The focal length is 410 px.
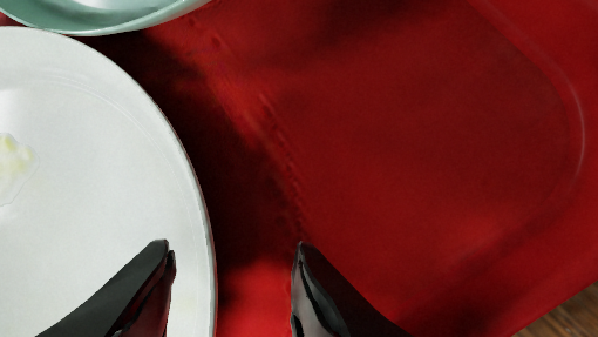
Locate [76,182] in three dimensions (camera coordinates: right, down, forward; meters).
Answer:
(-0.083, 0.005, 0.144)

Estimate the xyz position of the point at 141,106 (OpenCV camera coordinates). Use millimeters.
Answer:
(-55, -22, 136)

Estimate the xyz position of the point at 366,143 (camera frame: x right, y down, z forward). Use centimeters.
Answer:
(2.0, -0.8, 13.5)

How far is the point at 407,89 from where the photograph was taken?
0.14 metres

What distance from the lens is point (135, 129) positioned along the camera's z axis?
14.3 centimetres

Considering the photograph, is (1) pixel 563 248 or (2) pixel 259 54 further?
(2) pixel 259 54

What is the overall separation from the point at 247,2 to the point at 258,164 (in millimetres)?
59

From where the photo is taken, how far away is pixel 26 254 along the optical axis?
0.471 ft

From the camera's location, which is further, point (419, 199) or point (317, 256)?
point (419, 199)

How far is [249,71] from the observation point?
0.472 feet

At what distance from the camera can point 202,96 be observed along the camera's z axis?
5.72 inches

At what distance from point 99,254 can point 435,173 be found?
0.380 ft

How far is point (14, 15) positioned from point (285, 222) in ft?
0.41

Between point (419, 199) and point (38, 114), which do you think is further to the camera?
point (38, 114)

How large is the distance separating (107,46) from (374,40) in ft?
0.33

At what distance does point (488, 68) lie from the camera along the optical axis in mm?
133

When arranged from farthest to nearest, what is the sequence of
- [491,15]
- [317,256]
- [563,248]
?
[491,15]
[563,248]
[317,256]

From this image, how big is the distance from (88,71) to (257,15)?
6.5cm

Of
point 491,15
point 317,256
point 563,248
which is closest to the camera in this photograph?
point 317,256

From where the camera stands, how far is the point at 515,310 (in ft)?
0.35

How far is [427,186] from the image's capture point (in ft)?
0.43

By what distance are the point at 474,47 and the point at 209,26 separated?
0.288ft

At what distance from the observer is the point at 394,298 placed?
0.13 meters
